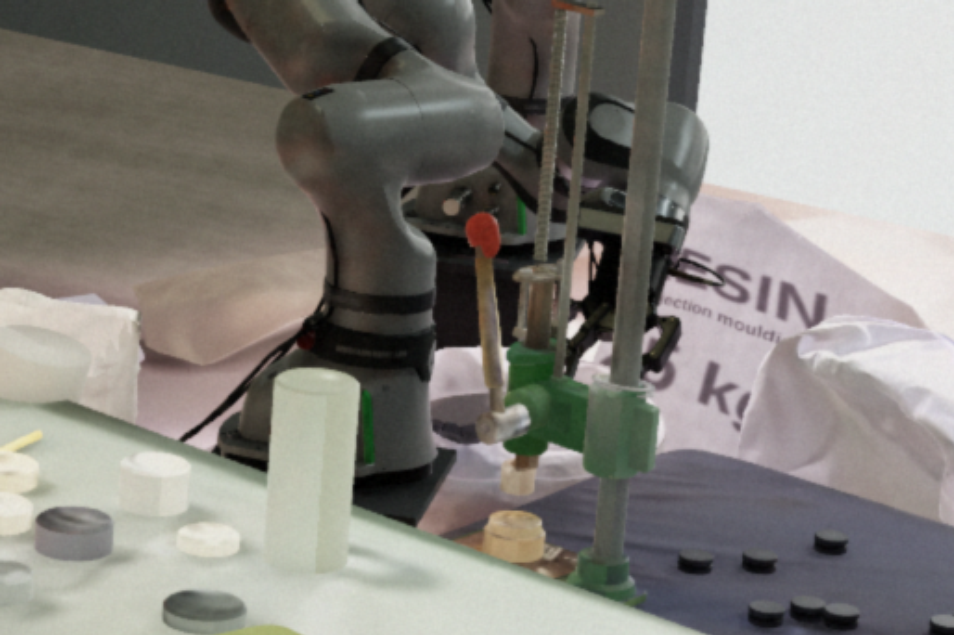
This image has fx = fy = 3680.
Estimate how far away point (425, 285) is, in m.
3.70
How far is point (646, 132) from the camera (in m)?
3.35
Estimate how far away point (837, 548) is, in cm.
366.6
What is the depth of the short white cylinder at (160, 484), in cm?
304.9
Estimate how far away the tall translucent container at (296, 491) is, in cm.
296.5
